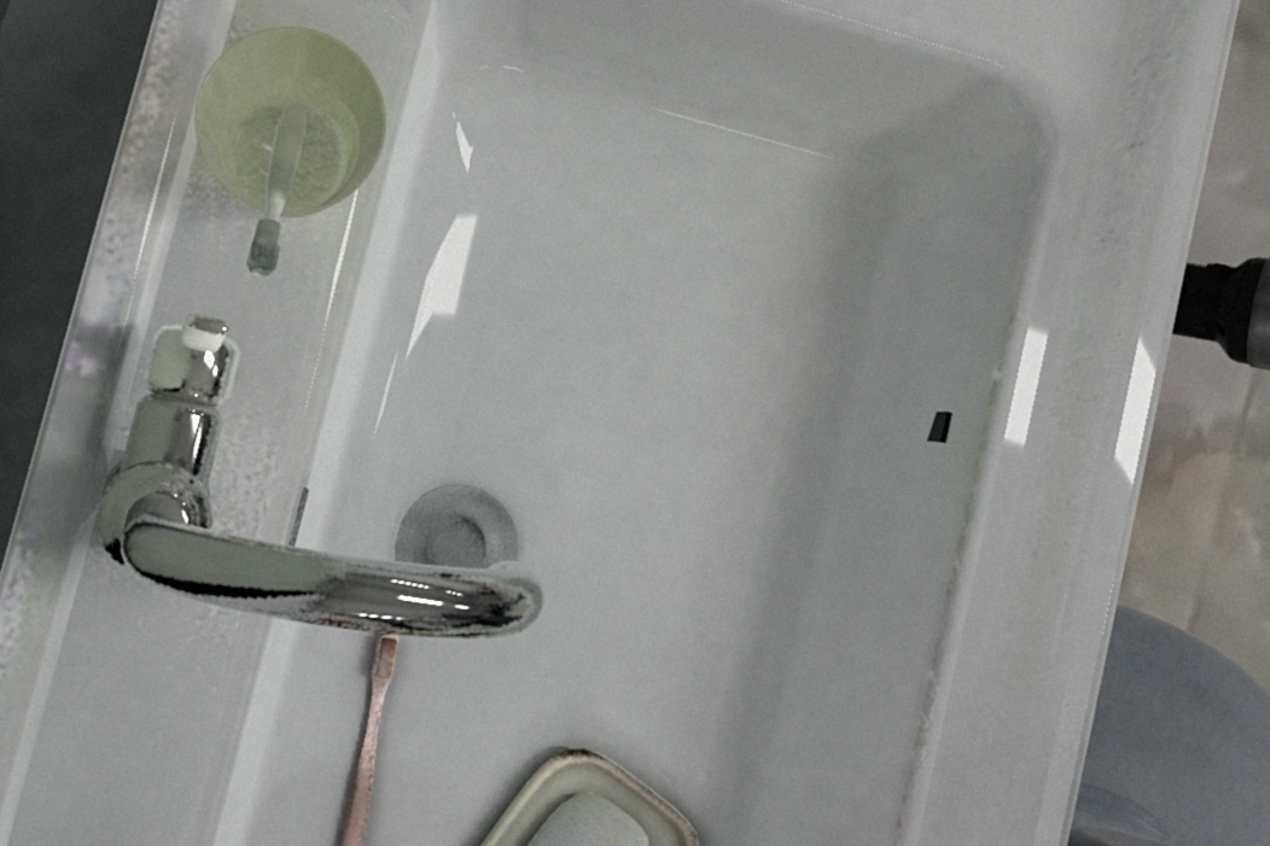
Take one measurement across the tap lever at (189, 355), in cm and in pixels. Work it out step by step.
Actual size ≈ 3.5 cm
Opposite edges: (151, 347), (236, 367)
Apparent size = √((236 - 151)² + (367 - 347)²) = 87 px
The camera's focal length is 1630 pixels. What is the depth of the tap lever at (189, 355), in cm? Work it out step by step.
Distance = focal length · actual size / apparent size = 1630 · 3.5 / 87 = 65.6 cm
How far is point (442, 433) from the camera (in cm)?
89.5
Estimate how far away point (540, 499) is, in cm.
90.1
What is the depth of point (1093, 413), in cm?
78.7
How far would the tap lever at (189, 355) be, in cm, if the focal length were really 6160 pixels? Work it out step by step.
Distance = focal length · actual size / apparent size = 6160 · 3.5 / 87 = 247.8 cm
